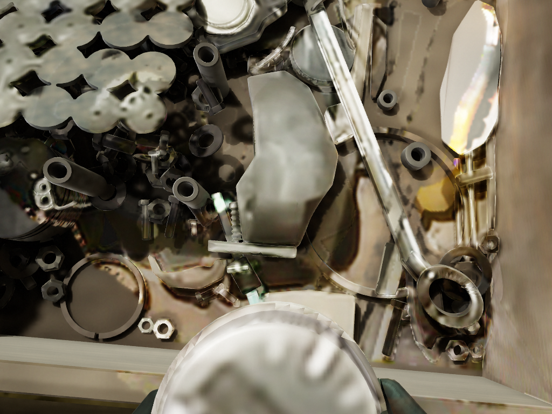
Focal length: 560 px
How would the gripper need to translate, in its own coordinates, for its tips to touch the grey perforated plate at column 75, row 18, in millimetres?
Left by 89 mm, up by 34 mm, forward by 217 mm.
Left/right offset of the piston ring at column 67, row 280 with respect to the end effector, in millimetres?
Left by 103 mm.
Would you say the bright nut at column 156, row 326 is less than 90 mm from the gripper's fingertips?
No.
Where's the ring spanner at column 362, row 129 relative to the claw, left or right?
Right.
To grab the hexagonal nut at column 465, row 348, do I steer left or right?
Right.
How far in the gripper's pointing direction does the hexagonal nut at column 465, row 348 lie beyond the fingertips, in millimetres?
152 mm.
